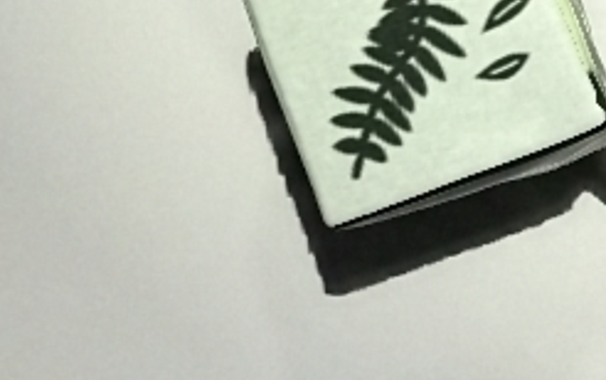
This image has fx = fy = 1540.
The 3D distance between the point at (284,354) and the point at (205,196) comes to 0.056 m.
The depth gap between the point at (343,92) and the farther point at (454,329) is 0.076 m.
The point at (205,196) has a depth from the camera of 0.492 m.
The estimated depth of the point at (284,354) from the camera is 0.488 m.
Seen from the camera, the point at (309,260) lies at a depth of 0.484 m.
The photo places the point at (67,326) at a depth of 0.508 m.
